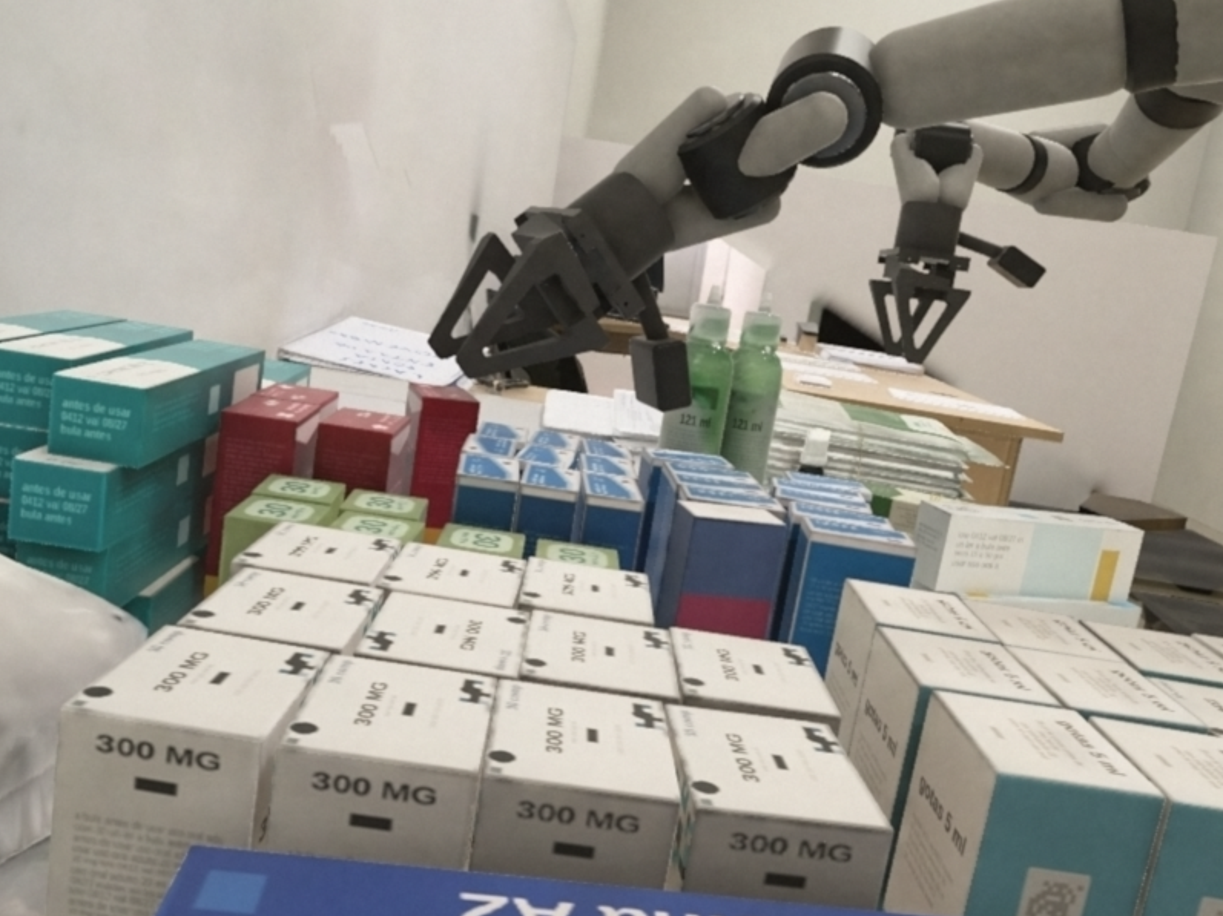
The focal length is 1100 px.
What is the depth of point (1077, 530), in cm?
67.3
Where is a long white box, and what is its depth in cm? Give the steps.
Location: (1065, 554)
Edge pixels: (1021, 596), (1029, 509)
Apparent size = sqrt((1029 - 1021)^2 + (596 - 509)^2) = 87 px
True size ≈ 5.6 cm
Distance = focal length * true size / apparent size = 1100 * 5.6 / 87 = 70.8 cm
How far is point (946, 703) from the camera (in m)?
0.297
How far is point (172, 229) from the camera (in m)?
1.096
